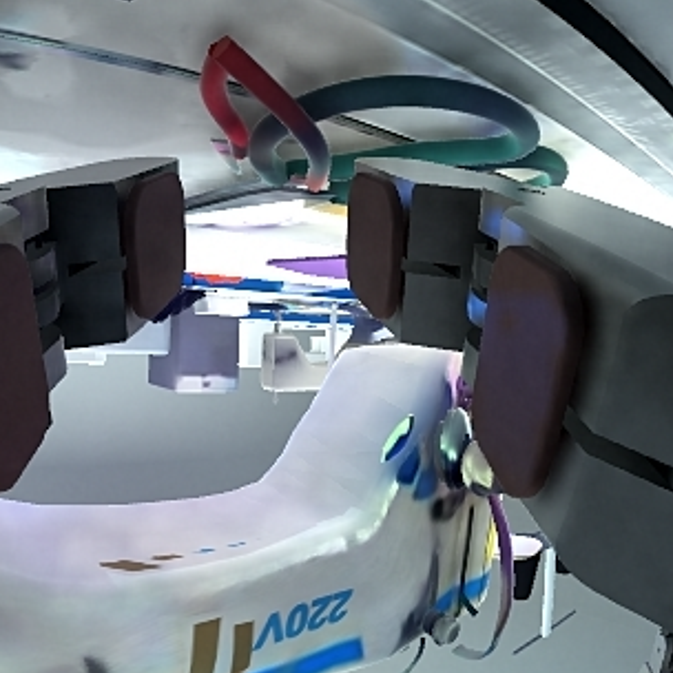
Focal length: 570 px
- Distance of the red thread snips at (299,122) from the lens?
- Approximately 12.2 cm.
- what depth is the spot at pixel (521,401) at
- The depth is 6.6 cm.
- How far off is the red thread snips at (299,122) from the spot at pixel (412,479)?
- The distance is about 17.2 cm.
